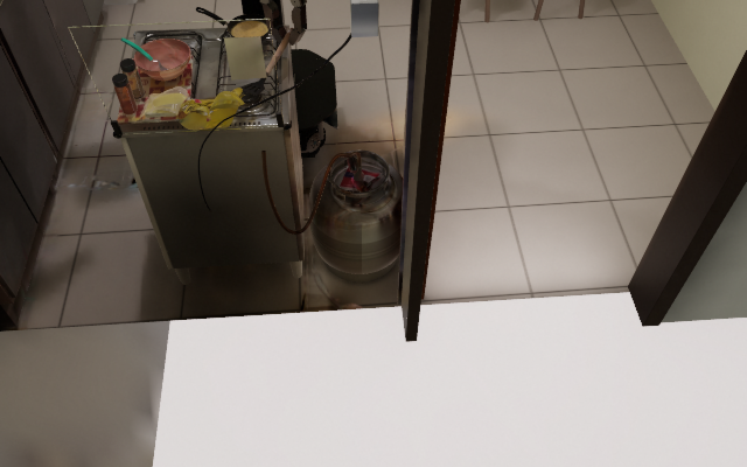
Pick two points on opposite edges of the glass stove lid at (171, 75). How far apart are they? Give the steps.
Actual size: about 46.3 cm
Edges: (93, 82), (276, 66)
Size in pixels = sqrt((276 - 93)^2 + (82 - 66)^2) = 184 px
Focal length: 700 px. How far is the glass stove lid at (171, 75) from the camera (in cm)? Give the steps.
Depth = focal length * actual size / size in pixels = 700 * 46.3 / 184 = 176.1 cm
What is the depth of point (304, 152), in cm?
288.5
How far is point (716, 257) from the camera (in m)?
2.24
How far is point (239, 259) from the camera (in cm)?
249.9
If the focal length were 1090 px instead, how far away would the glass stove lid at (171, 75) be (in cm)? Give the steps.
Depth = focal length * actual size / size in pixels = 1090 * 46.3 / 184 = 274.3 cm
